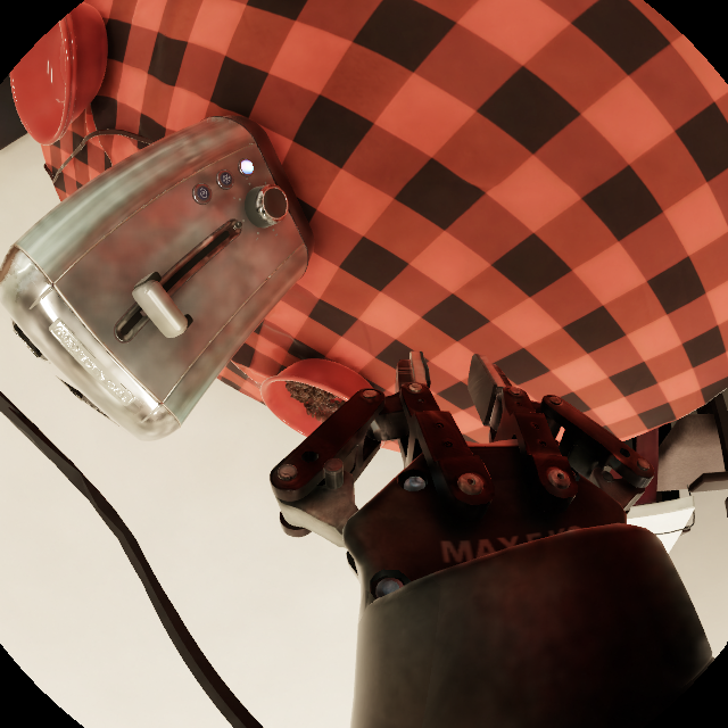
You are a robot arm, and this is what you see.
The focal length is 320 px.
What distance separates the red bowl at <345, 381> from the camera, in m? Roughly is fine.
That's 0.32m.
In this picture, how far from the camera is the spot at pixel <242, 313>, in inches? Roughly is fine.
Its depth is about 7in.
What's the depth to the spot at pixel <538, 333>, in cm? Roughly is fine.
The spot at pixel <538, 333> sits about 23cm away.
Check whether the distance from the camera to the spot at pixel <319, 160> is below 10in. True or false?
True
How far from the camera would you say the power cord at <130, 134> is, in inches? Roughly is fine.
I'd estimate 7in.
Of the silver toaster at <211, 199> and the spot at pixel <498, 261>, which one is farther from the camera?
The spot at pixel <498, 261>.
